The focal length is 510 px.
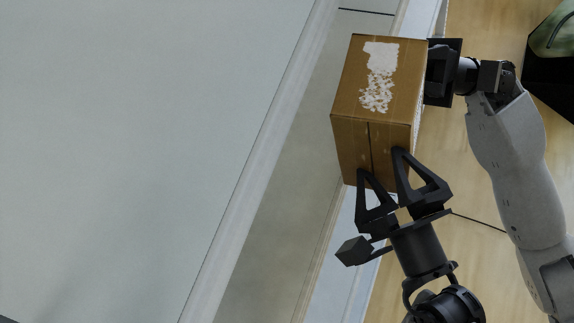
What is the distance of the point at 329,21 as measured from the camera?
21.81 inches

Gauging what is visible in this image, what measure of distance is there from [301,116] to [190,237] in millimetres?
498

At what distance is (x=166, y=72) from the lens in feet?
1.680

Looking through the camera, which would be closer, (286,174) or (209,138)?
(209,138)

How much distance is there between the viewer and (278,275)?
76.1 cm

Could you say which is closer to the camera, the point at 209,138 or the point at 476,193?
the point at 209,138

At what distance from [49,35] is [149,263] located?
0.314 metres

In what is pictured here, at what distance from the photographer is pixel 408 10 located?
5.163 ft

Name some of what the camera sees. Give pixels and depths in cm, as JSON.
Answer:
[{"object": "brown cardboard parcel", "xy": [374, 79], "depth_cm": 62.0}]

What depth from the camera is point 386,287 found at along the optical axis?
6.474 ft

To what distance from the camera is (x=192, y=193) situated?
44.0 cm

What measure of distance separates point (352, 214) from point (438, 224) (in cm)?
88.5

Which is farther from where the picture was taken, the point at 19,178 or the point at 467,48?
the point at 467,48

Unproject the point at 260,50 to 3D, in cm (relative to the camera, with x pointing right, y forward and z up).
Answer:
(-2.6, 50.2, 11.1)

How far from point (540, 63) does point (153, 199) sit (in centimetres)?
208.4

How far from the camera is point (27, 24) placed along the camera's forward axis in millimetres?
587

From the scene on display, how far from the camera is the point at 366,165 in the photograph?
696mm

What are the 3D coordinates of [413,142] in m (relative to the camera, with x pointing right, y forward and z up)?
(0.168, 0.668, 0.025)
